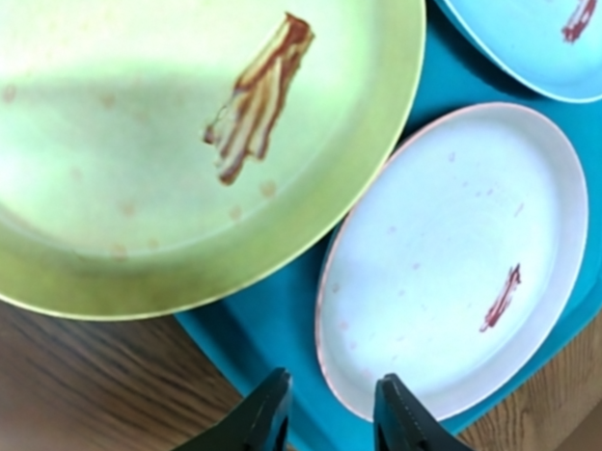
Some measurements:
**Question:** What is the depth value of the spot at column 262, row 21 in centimetres? Return JSON.
**Answer:** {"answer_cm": 11.0}

**Question:** What is the depth value of the spot at column 416, row 281 in centimetres? Return JSON.
**Answer:** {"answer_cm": 17.0}

**Question:** What is the depth value of the spot at column 102, row 272 in centimetres? Return JSON.
**Answer:** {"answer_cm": 10.4}

**Question:** What is the depth value of the spot at column 228, row 375 in centimetres? Return JSON.
**Answer:** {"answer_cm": 14.0}

**Question:** What is the depth value of the spot at column 104, row 250 in centimetres? Return JSON.
**Answer:** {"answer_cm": 10.6}

**Question:** What is the depth value of the spot at column 141, row 54 in centimetres? Return JSON.
**Answer:** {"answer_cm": 9.7}

**Question:** Checking: how far is the spot at column 87, row 143 from the spot at column 228, row 375 in centimetres? Return JSON.
**Answer:** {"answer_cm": 10.4}

